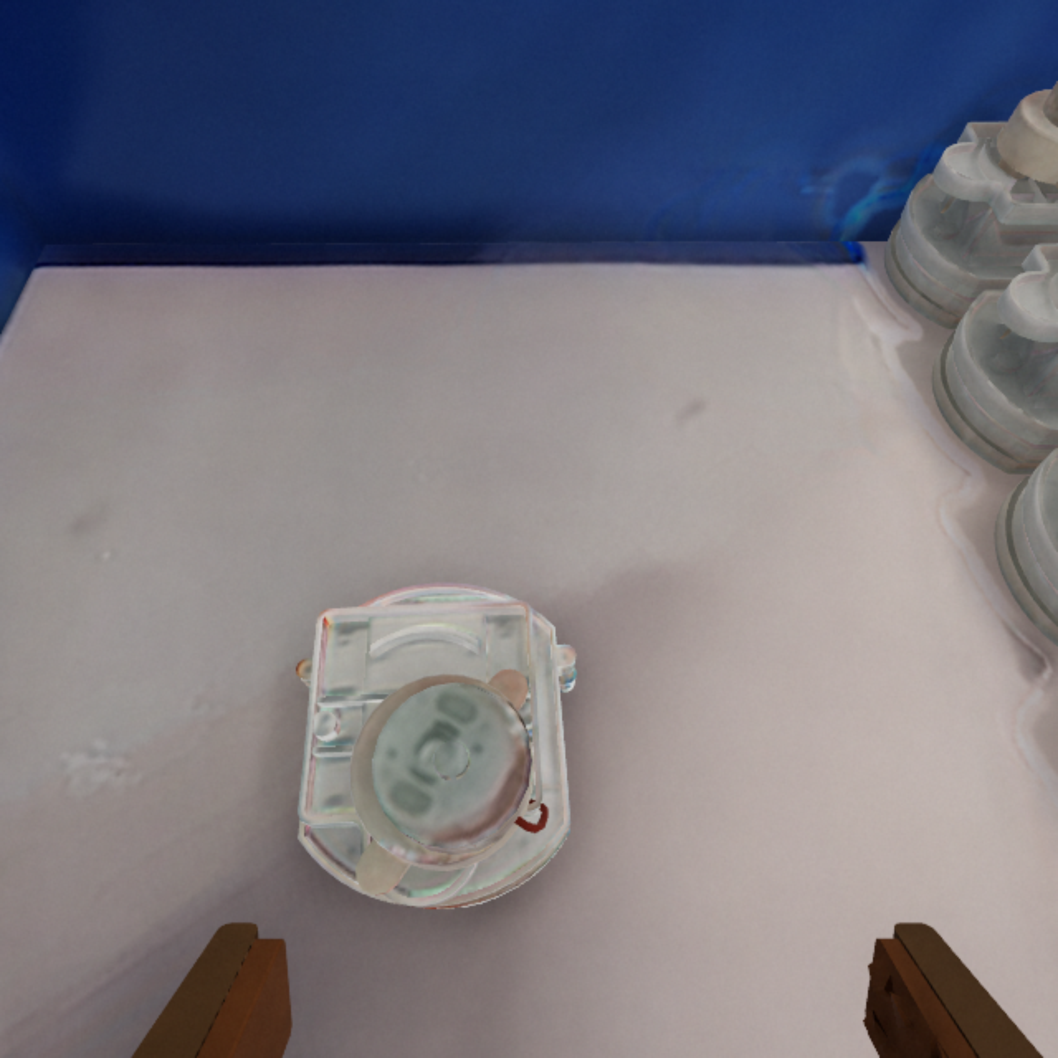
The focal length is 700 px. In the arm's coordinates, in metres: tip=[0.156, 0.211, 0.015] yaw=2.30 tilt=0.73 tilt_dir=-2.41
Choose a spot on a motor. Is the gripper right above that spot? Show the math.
Motor: at (452, 739)
Spot straight below the gripper: (549, 957)
Offset right in the image ~ -0.017 m
Offset up in the image ~ 0.031 m
Image right, in the arm's axes = (cos(yaw), sin(yaw)) = (cos(2.30), sin(2.30)) = (-0.666, 0.746)
Image up, in the arm's axes = (-sin(yaw), cos(yaw)) = (-0.746, -0.666)
Move = offset right * image right + offset up * image up = -0.017 * (-0.666, 0.746) + 0.031 * (-0.746, -0.666) = (-0.012, -0.033) m
Goal = tip + move = (0.156, 0.211) + (-0.012, -0.033) = (0.144, 0.178) m
Length of the move = sqrt((-0.012)**2 + (-0.033)**2) = 0.035 m
Lined up (within 0.02 m)? 0.035 >= 0.02, so no
